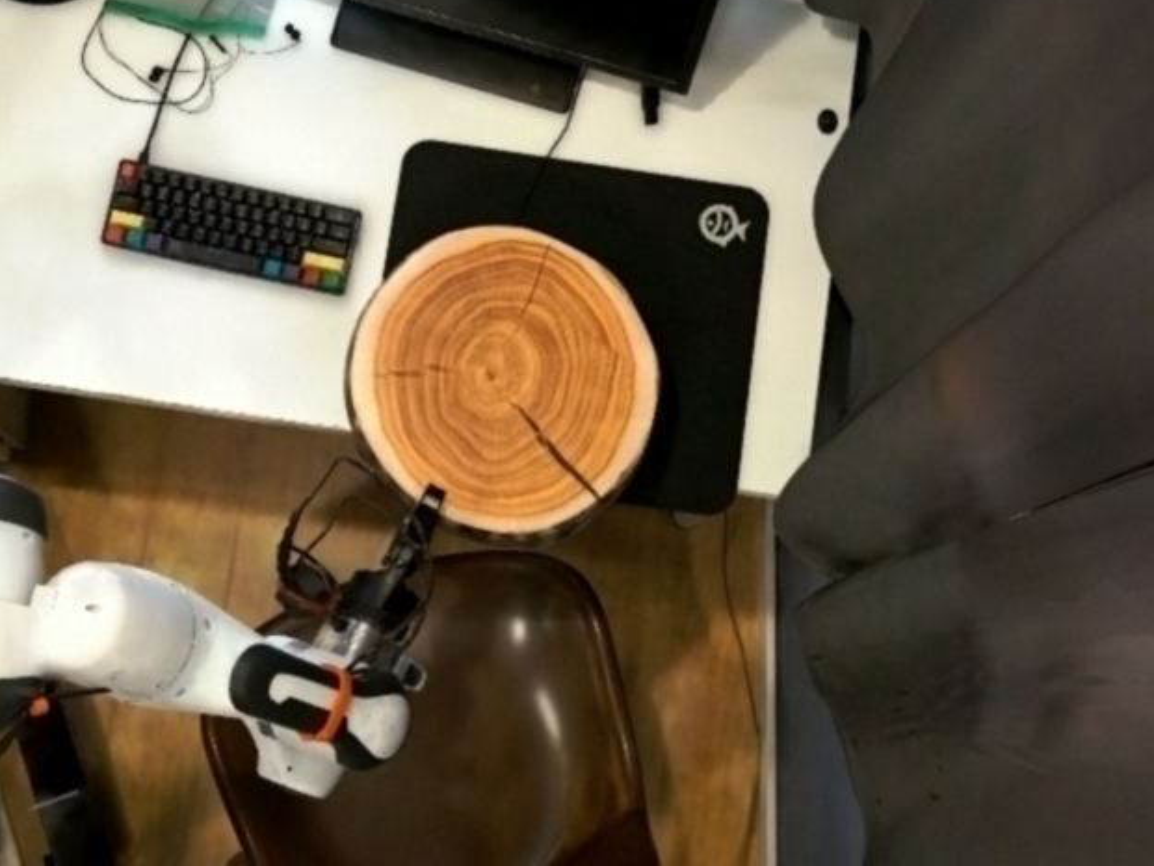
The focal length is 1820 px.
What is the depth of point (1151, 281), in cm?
104.2
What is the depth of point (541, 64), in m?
2.238
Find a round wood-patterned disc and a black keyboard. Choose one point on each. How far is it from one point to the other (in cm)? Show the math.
Round wood-patterned disc: pixel (563, 365), depth: about 201.4 cm
Black keyboard: pixel (227, 218), depth: about 215.6 cm
Offset in the image plane: about 43.2 cm
Depth offset = 215.6 - 201.4 = 14.2 cm
Straight-line distance = sqrt(offset in the image plane^2 + depth offset^2) = sqrt(43.2^2 + 14.2^2) = 45.5 cm
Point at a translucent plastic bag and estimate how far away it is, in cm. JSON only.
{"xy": [223, 0], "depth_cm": 224.1}
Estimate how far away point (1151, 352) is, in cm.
106.3
